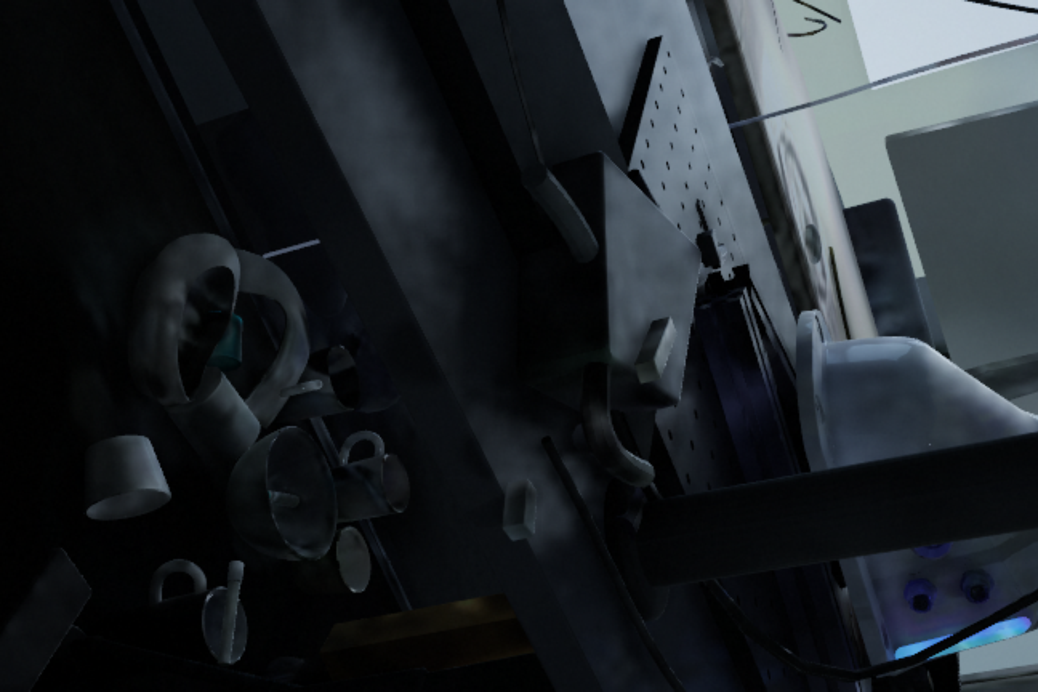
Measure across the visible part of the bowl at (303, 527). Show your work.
True size: about 17.0 cm
Opposite edges: (281, 428), (281, 559)
Apparent size = 559 - 428 = 131 px
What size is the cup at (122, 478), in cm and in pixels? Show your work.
True size: about 8.6 cm
Opposite edges: (85, 478), (164, 478)
Apparent size = 164 - 85 = 79 px
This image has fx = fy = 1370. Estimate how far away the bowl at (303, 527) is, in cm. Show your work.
Distance = focal length * true size / apparent size = 1370 * 17.0 / 131 = 177.8 cm
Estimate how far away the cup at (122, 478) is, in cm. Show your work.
Distance = focal length * true size / apparent size = 1370 * 8.6 / 79 = 149.1 cm
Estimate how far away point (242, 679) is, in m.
1.388
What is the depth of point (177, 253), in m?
1.743
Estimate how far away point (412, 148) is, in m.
0.443
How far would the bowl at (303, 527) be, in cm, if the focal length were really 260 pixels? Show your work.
Distance = focal length * true size / apparent size = 260 * 17.0 / 131 = 33.7 cm
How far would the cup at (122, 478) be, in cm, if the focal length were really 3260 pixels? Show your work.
Distance = focal length * true size / apparent size = 3260 * 8.6 / 79 = 354.9 cm
